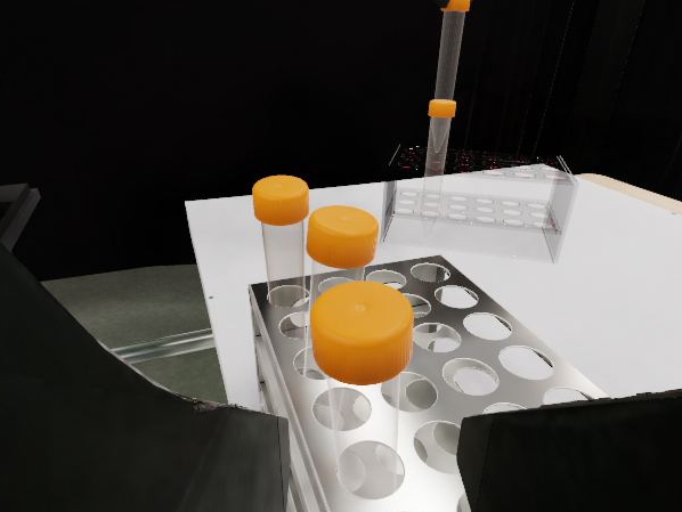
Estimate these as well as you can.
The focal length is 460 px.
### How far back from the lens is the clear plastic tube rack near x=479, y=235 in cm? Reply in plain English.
From the lens, the clear plastic tube rack near x=479, y=235 is about 43.0 centimeters away.

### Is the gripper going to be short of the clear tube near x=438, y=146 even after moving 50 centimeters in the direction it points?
No

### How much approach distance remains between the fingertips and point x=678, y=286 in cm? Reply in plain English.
The approach-axis offset between the TCP and point x=678, y=286 is 25.4 centimeters.

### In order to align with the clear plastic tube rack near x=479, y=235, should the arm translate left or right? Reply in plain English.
To reach the clear plastic tube rack near x=479, y=235, the hand has to go right.

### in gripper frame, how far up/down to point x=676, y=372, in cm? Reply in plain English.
For the arm to point straight at point x=676, y=372, its up/down shift in the end effector's frame is 9.9 centimeters down.

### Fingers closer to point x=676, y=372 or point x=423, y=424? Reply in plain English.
Measured against point x=423, y=424 and point x=676, y=372, the gripper tips sit closer to point x=423, y=424.

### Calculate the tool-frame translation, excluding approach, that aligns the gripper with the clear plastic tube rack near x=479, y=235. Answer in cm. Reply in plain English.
In gripper coordinates, pointing the fingers straight at the clear plastic tube rack near x=479, y=235 calls for a shift of 12.8 centimeters right and 7.1 centimeters down.

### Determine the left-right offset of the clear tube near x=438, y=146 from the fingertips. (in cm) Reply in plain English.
The TCP must translate sideways to align with the clear tube near x=438, y=146, by 7.6 centimeters right.

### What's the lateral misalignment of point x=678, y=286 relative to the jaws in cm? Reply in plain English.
To line the gripper up with point x=678, y=286, it needs to move 26.2 centimeters right.

